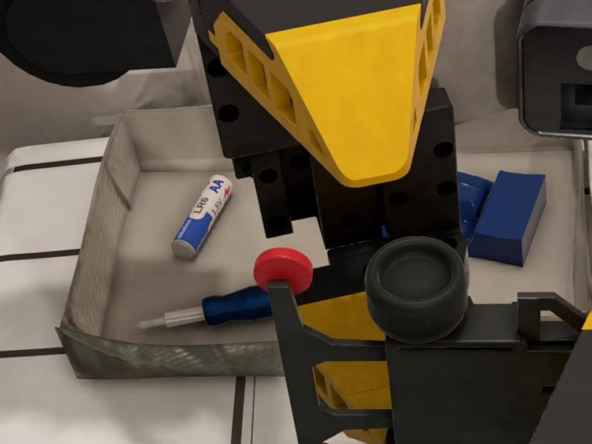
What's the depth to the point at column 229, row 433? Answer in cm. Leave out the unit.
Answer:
56.7
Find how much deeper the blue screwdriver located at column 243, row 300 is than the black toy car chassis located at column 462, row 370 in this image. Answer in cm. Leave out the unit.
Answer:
29.8
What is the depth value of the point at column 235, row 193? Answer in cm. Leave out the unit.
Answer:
67.0
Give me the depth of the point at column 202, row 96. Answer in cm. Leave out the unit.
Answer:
75.7
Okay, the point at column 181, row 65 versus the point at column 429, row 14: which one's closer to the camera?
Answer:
point at column 429, row 14
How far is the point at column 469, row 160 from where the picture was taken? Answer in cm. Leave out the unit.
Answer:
66.2
